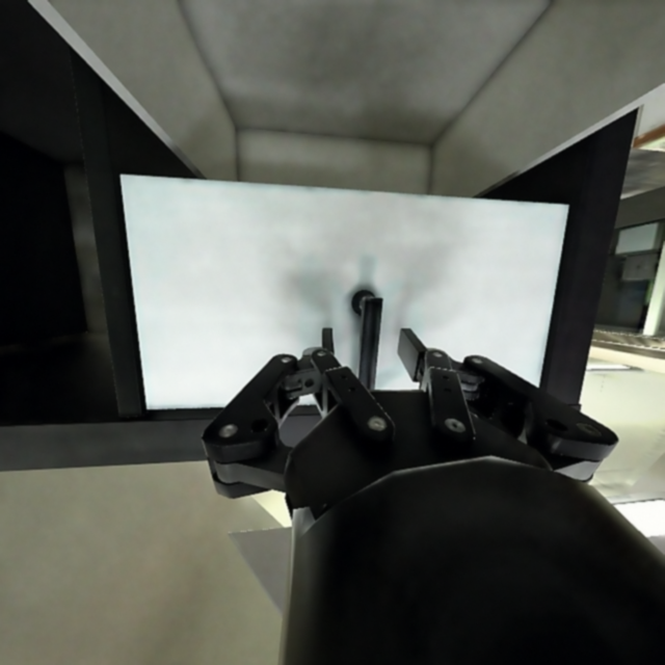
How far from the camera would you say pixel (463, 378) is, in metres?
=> It's about 0.121 metres away.
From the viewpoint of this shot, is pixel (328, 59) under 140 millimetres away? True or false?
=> False
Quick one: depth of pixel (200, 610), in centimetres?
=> Its depth is about 73.1 centimetres.
